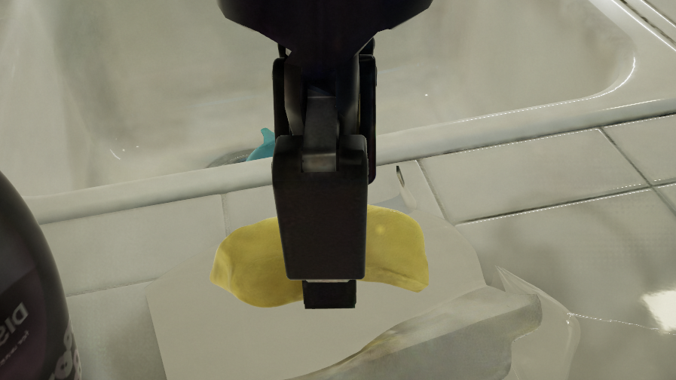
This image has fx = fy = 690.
**i need the depth for the spot at pixel (641, 54)
[a] 11.3 inches [b] 28.6 inches [c] 18.0 inches [d] 7.1 inches**
c

**Which is at less depth: the spot at pixel (249, 75) or the spot at pixel (353, 82)?
[a] the spot at pixel (353, 82) [b] the spot at pixel (249, 75)**
a

**How far is the spot at pixel (226, 179) from me, looking through this camera?
[a] 7.7 inches [b] 15.1 inches**
b

**Depth check: is the spot at pixel (51, 335) in front of the spot at pixel (109, 293) from the camera's point of view?
[a] No [b] Yes**
b

